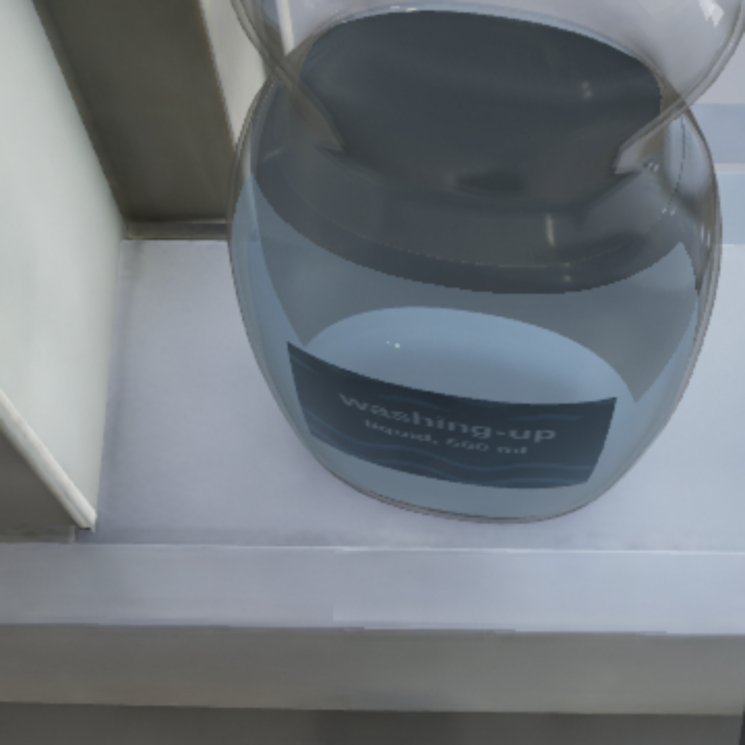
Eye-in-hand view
Question: Forward distance along the gripper's axis, fingertips to pixel (710,514) in inches?
Answer: Around 6.5 inches to go.

Question: Forward distance along the gripper's axis, fingertips to pixel (67,348) in inches?
Answer: Around 6.5 inches to go.

Question: sideways offset pixel (67,348) vs gripper
Give it in inches.
Answer: Should be 2.6 inches left.

Question: how far sideways is pixel (710,514) from the tool tip
Give it in inches.
Answer: My estimate is 3.2 inches right.

